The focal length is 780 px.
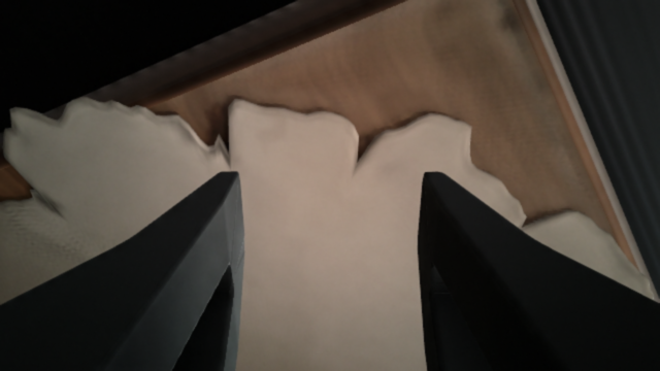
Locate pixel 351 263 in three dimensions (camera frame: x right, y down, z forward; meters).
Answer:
(0.006, 0.022, 0.216)

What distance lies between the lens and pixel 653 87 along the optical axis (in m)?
0.19

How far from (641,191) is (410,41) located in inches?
3.56

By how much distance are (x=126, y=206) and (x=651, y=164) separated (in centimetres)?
14.2

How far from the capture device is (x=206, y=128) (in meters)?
0.19

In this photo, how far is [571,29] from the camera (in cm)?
18.4

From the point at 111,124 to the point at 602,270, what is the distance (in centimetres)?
13.3

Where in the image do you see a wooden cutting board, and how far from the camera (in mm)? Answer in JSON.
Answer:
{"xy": [541, 119], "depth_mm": 177}

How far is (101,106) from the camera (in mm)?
189

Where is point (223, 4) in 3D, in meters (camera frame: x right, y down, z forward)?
(-0.026, -0.045, 0.191)

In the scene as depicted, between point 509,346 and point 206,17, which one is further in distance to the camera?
point 206,17

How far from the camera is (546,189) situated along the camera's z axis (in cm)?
19.2

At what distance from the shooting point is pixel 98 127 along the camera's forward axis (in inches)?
7.59

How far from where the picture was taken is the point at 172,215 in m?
0.09

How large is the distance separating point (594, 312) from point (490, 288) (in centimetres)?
1.2

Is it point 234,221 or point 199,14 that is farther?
point 199,14

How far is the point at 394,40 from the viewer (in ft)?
0.55

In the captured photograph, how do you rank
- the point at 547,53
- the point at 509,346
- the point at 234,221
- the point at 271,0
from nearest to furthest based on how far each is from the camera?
1. the point at 509,346
2. the point at 234,221
3. the point at 547,53
4. the point at 271,0
